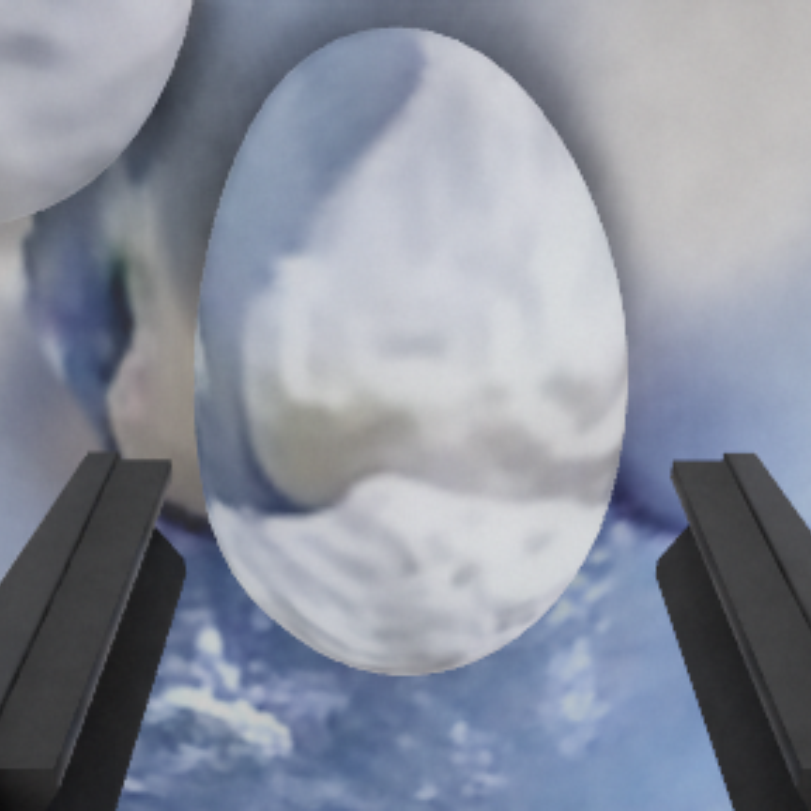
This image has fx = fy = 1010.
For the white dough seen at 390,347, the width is 2.8 inches.
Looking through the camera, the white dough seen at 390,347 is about 6.3 inches away.
